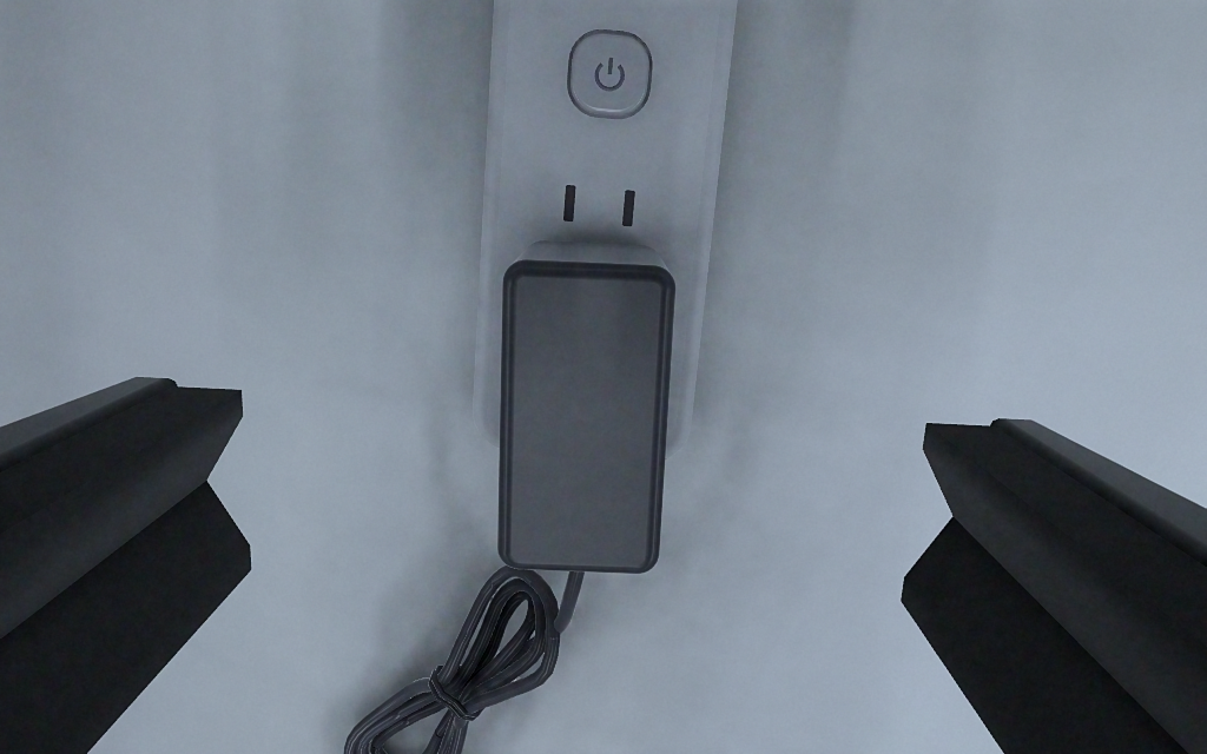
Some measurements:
The distance from the camera to the black power adapter near (556, 483) is 0.15 m.
The range from the camera to the black power adapter cable near (477, 670) is 0.23 m.
The black power adapter near (556, 483) has a width of 0.03 m.
